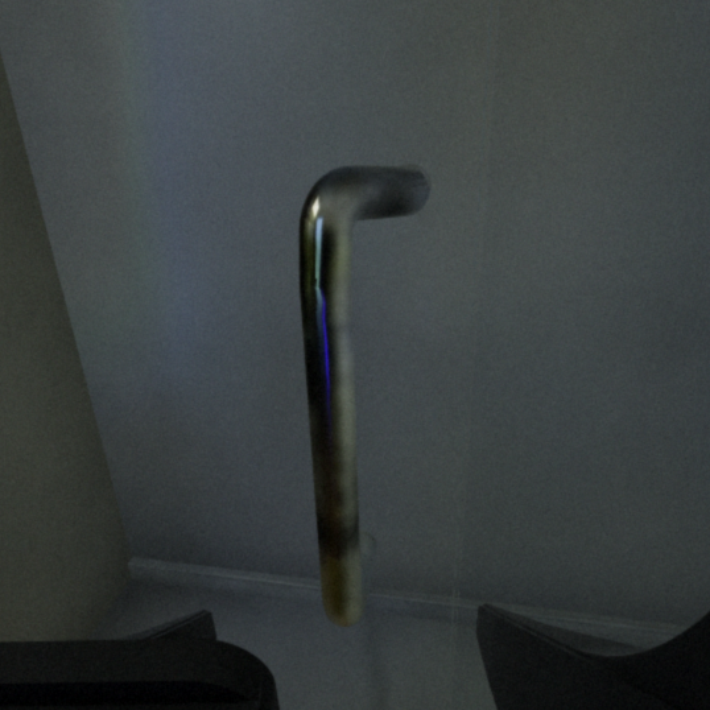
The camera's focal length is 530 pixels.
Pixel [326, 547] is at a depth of 229 millimeters.
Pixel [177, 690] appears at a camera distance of 32 millimeters.
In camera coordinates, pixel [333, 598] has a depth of 240 millimeters.
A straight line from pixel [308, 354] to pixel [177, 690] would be 167 millimeters long.
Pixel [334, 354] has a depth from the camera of 194 millimeters.
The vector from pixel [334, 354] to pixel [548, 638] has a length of 118 millimeters.
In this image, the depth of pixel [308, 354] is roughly 198 millimeters.
